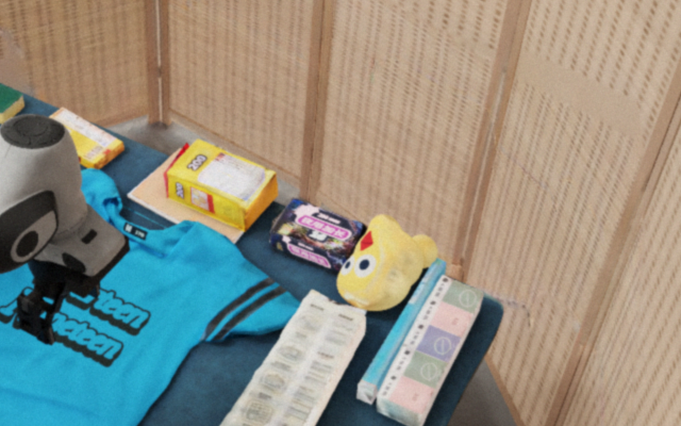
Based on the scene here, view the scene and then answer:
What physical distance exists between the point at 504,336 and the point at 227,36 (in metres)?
1.030

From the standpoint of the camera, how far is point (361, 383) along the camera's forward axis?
173.9 cm

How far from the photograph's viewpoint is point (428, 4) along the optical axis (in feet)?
7.867

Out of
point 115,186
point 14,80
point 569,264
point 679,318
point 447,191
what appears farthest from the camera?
point 14,80

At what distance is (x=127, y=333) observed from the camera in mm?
1819

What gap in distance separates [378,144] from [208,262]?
3.121ft

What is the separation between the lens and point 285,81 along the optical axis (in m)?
2.889

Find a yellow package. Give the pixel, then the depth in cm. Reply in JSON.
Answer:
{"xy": [199, 183], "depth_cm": 194.8}

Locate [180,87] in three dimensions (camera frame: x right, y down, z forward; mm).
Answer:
(-440, -343, 3162)

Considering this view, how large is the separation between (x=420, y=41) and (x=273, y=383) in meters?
1.033

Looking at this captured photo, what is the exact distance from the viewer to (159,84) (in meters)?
3.205

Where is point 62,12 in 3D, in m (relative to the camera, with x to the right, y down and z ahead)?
(-0.688, -0.496, 2.856)

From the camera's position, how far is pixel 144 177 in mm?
2054

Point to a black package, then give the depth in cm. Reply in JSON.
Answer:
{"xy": [318, 229], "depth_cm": 194.0}

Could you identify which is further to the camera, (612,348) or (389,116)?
(389,116)

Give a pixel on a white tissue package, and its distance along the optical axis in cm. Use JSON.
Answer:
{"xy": [276, 418], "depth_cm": 165.5}

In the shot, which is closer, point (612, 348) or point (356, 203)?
point (612, 348)

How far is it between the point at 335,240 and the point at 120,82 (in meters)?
1.392

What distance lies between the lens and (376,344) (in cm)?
184.1

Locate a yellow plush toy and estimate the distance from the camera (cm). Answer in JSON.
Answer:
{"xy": [393, 262], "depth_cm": 183.9}

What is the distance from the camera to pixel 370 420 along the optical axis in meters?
1.746
